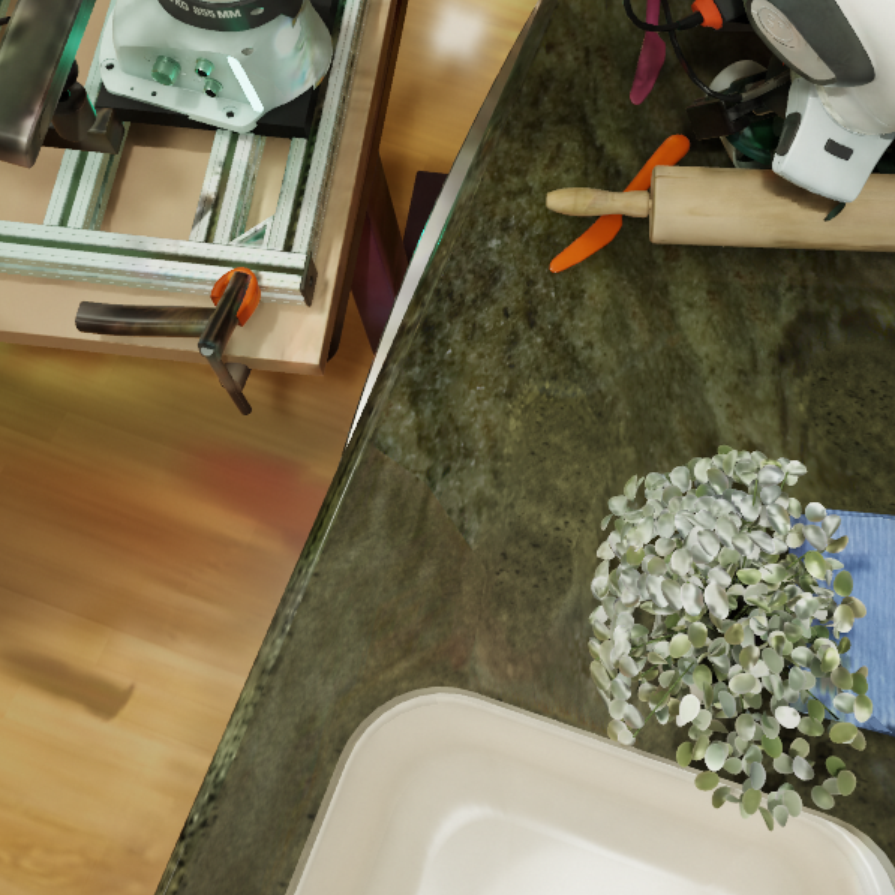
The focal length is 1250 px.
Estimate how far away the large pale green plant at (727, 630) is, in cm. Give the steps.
Actual size ≈ 22.0 cm
Endpoints: (716, 456), (739, 810)
Apparent size = √((739 − 716)² + (810 − 456)²) = 355 px
Distance from the camera = focal length × actual size / apparent size = 1250 × 22.0 / 355 = 77.5 cm
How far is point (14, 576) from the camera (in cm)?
187.2
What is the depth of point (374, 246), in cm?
148.0
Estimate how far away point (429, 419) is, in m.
1.00
